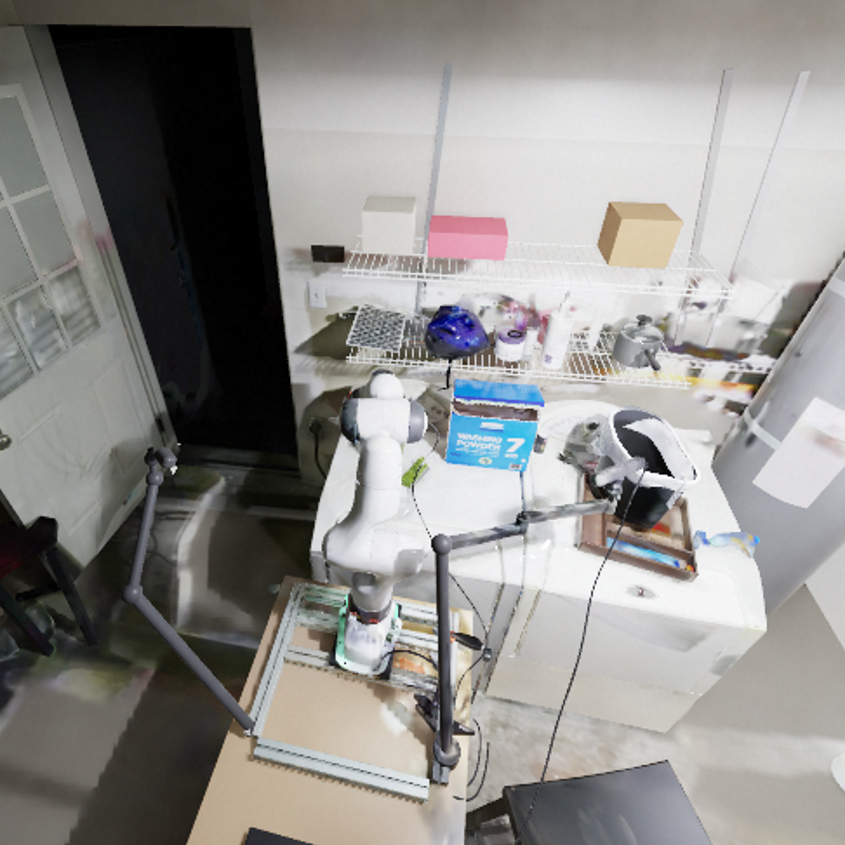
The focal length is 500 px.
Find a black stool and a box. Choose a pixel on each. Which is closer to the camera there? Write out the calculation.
Black stool: pixel (583, 831), depth ≈ 121.3 cm
Box: pixel (623, 226), depth ≈ 155.8 cm
Compare the depths: 121.3 < 155.8
Answer: black stool
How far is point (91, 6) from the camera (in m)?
1.57
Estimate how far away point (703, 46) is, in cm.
141.0
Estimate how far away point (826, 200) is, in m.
1.60
